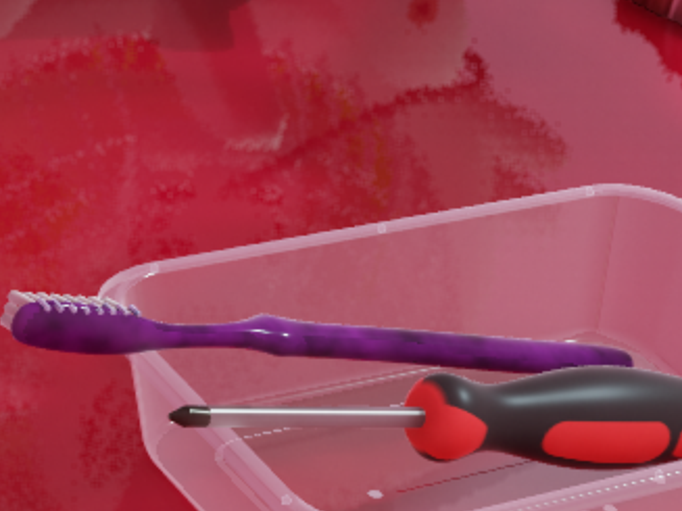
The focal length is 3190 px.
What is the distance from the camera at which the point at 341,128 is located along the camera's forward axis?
2.979 ft

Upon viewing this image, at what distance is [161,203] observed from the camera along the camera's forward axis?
85.4 cm

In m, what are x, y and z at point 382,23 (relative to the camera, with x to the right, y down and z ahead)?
(0.013, -0.070, 0.973)

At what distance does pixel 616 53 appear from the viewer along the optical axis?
979 millimetres

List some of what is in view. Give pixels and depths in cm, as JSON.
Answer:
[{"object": "purple toothbrush", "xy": [57, 313], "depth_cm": 69.0}]

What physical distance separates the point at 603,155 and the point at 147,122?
0.432 feet

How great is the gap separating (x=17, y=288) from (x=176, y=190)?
0.073m

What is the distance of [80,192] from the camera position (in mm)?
853

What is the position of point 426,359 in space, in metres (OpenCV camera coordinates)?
(0.020, 0.025, 0.756)

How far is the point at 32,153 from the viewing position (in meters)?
0.868

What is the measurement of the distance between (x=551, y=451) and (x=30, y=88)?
0.234 m

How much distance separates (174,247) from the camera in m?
0.834

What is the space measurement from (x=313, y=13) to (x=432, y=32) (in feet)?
0.120

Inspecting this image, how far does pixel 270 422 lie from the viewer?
27.20 inches

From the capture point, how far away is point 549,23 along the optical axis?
991 mm
